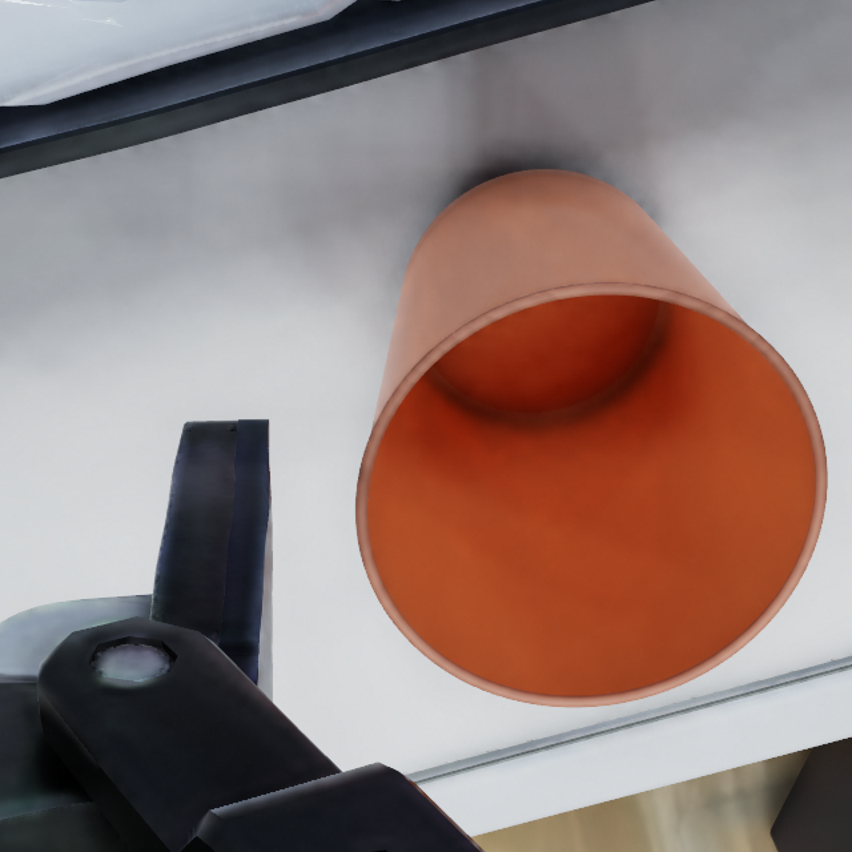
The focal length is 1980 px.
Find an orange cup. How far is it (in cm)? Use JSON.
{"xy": [533, 393], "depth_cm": 22.2}
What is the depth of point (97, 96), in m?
0.173
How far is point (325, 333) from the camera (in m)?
0.219
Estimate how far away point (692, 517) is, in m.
0.196
